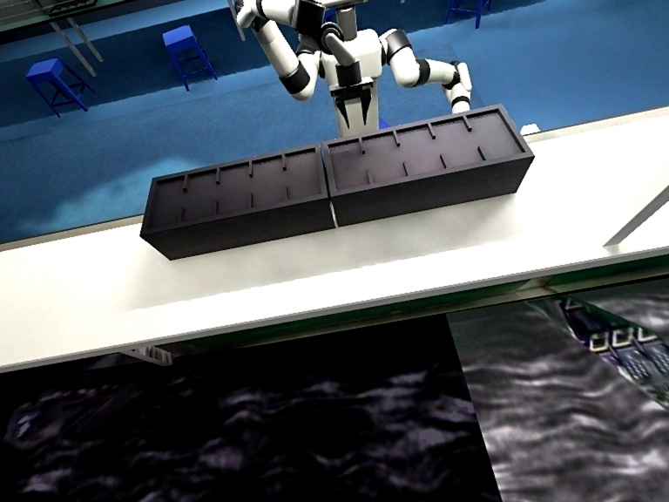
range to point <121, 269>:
37.3 in.
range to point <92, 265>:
38.3 in.
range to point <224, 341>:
48.6 in.
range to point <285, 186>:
32.7 in.
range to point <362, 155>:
33.8 in.
